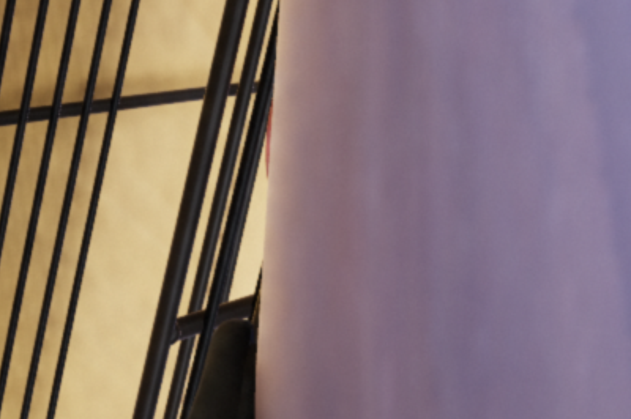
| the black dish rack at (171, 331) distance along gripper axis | 10.9 centimetres |
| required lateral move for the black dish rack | Left |
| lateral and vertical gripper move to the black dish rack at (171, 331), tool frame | Left: 2.8 centimetres, then down: 9.7 centimetres |
